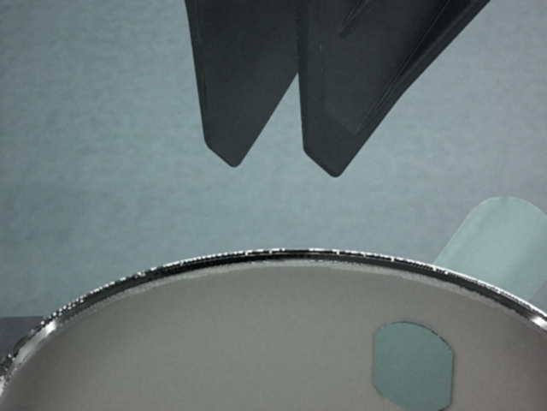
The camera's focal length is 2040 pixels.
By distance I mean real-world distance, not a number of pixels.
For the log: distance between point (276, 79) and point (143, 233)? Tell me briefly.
Approximately 1772 millimeters.
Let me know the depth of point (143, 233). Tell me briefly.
Depth: 2346 millimeters.
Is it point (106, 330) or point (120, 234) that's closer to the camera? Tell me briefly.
point (106, 330)
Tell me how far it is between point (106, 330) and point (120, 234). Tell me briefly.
Roughly 1759 millimeters in a straight line.
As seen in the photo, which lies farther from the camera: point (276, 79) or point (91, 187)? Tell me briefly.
It's point (91, 187).
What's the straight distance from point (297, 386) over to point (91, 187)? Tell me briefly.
Roughly 1833 millimeters in a straight line.
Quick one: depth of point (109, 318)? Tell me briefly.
589 millimeters from the camera.
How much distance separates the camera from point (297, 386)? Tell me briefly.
Around 626 millimeters.
